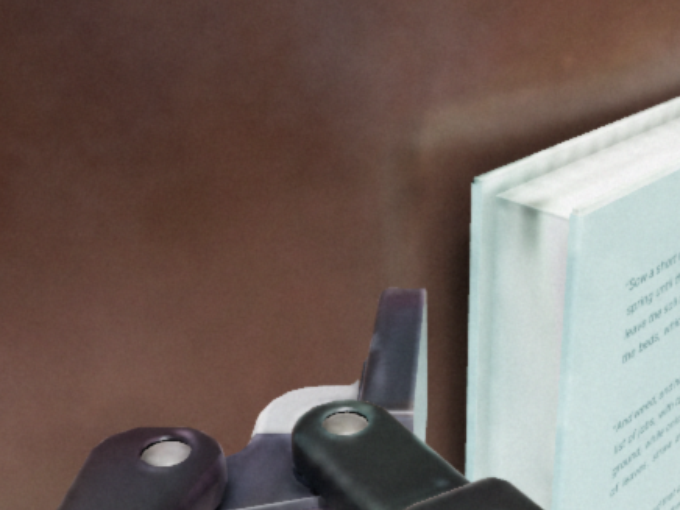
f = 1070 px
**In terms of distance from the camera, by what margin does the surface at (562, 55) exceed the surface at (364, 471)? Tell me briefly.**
The surface at (562, 55) sits 4.4 inches further back.

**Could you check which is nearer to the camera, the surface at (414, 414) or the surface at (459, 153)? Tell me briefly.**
That would be the surface at (414, 414).

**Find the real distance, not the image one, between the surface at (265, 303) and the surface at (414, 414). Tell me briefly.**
That's roughly 3.0 inches.

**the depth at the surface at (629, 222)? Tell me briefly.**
Its depth is about 7.7 inches.

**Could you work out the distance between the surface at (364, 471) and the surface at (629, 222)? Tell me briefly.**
I get 4.1 inches.

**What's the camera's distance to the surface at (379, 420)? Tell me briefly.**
Somewhere near 4.7 inches.

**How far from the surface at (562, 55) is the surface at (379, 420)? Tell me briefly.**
Roughly 4.9 inches in a straight line.

